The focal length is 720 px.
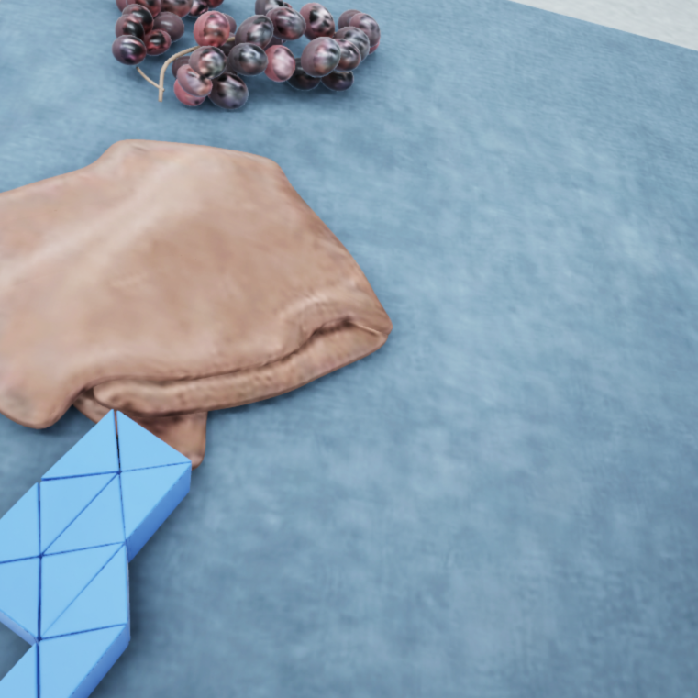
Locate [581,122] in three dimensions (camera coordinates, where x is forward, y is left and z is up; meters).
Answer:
(0.464, -0.156, 0.152)

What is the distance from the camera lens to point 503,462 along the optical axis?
0.31 meters

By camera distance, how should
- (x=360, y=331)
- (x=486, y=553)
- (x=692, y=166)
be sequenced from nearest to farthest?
(x=486, y=553) < (x=360, y=331) < (x=692, y=166)

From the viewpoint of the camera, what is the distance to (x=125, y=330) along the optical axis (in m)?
0.28

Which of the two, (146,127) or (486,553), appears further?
(146,127)

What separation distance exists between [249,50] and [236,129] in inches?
1.67

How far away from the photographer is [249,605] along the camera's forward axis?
256 millimetres

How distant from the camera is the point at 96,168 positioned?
1.107 feet

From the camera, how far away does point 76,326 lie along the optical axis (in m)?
0.28

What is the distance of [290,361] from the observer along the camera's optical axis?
300 millimetres

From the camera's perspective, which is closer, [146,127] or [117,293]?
[117,293]

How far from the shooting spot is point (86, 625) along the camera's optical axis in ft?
0.72

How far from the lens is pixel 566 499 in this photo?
30.3 cm

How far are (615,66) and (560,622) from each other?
1.364 feet

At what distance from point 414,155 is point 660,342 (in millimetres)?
172

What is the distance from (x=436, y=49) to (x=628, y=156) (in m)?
0.15

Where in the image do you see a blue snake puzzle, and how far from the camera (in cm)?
(86, 540), 23.3 cm

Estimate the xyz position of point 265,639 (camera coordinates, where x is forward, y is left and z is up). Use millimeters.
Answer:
(251, 28, -98)

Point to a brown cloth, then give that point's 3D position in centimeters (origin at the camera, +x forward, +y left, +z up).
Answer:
(241, 268), at (31.2, 4.6, 3.5)
